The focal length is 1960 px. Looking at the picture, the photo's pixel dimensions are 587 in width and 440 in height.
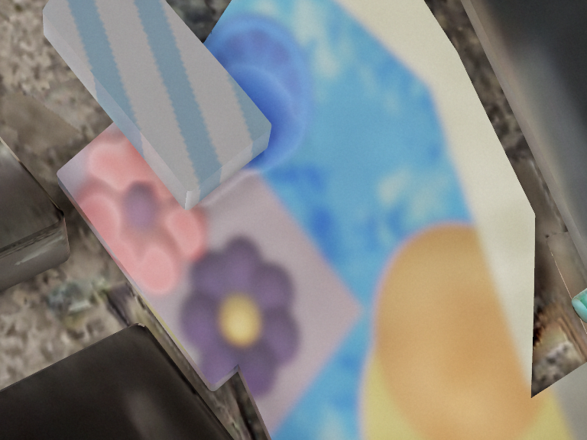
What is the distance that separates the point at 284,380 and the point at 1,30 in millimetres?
186

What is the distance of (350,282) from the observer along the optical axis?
2.418 feet

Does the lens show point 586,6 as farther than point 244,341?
Yes

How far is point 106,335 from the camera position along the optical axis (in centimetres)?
73.6

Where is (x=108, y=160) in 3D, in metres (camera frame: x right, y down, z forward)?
(-0.071, -0.023, 0.752)

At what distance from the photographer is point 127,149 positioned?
2.472 ft

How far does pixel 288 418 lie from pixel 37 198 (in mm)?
121

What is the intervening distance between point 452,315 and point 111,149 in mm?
145

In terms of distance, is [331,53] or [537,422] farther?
[331,53]

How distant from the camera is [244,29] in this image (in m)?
0.776

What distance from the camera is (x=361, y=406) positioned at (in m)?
0.719

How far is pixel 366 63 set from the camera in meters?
0.772

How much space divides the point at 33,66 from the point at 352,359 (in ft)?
0.577

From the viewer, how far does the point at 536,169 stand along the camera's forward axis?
0.770 m

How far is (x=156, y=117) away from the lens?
0.737 meters

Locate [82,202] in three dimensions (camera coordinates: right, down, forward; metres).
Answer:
(-0.080, -0.007, 0.744)
